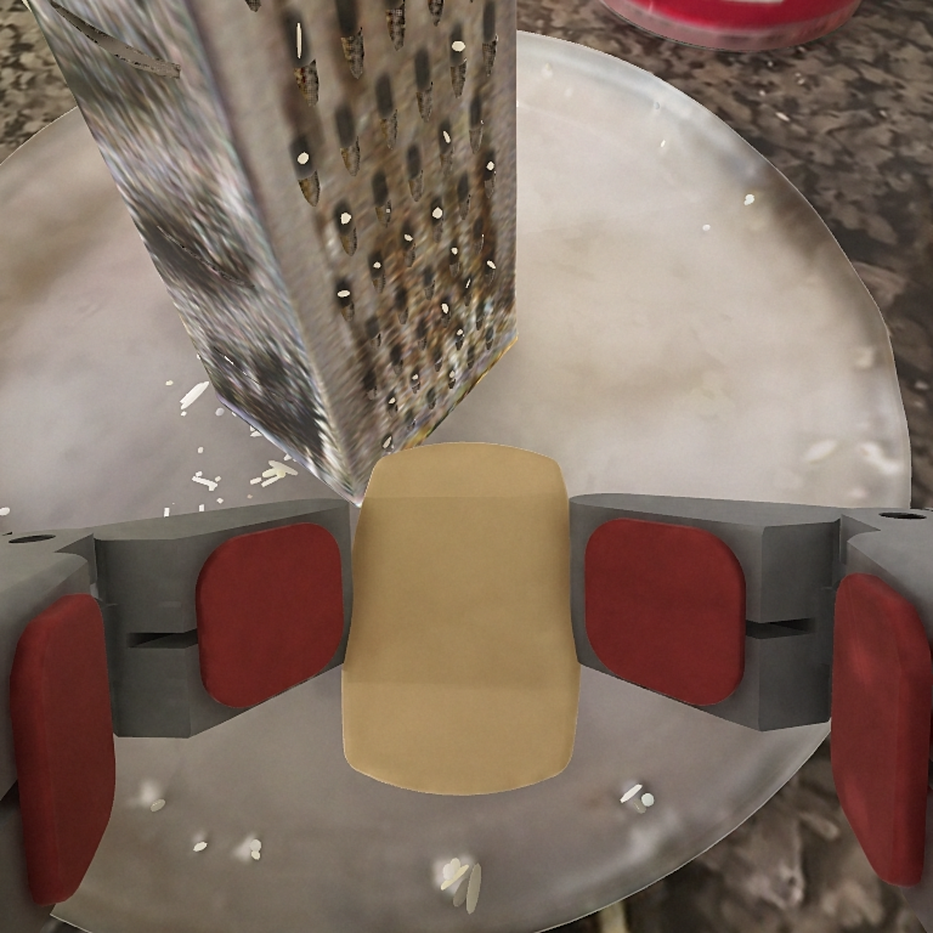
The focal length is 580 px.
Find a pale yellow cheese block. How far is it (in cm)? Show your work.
Position in the image: (485, 543)
Endpoints: (461, 442), (461, 795)
Apparent size = 795 - 442 = 353 px
Real size ≈ 7.6 cm
Depth = focal length · real size / apparent size = 580 · 7.6 / 353 = 12.5 cm
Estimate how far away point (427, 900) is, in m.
0.135
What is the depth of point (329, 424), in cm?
14.6
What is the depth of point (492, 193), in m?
0.148
